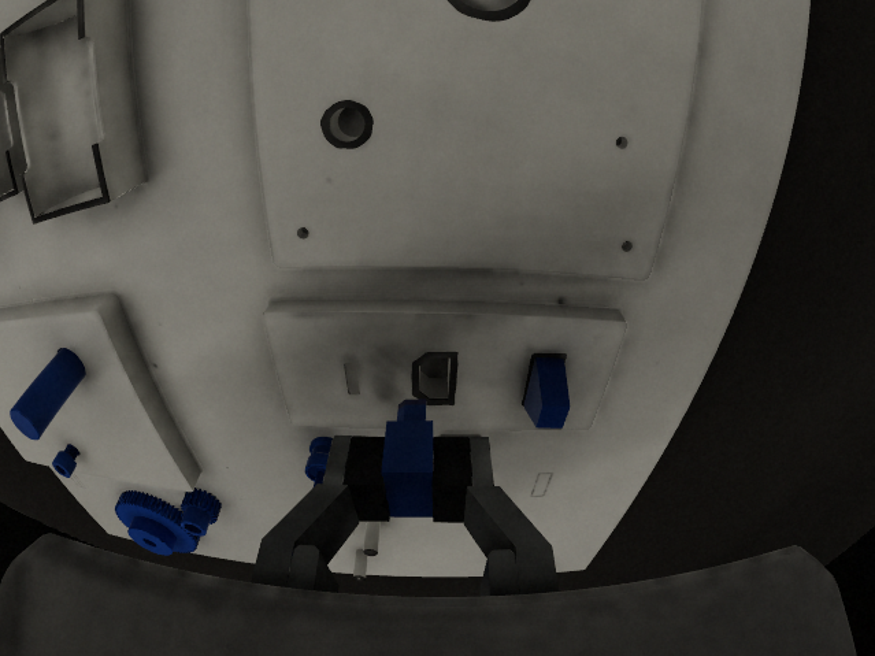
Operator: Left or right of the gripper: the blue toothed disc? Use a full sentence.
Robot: Compared with the jaws, the blue toothed disc is off to the left.
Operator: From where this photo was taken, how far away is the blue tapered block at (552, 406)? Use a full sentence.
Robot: Along the camera's viewing axis, the blue tapered block at (552, 406) is 123 mm out.
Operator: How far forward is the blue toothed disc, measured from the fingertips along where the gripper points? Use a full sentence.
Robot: The fingertips would draw even with the blue toothed disc after a forward move of 15 mm.
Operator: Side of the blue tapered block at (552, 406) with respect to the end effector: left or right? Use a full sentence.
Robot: To reach the blue tapered block at (552, 406), the hand has to go right.
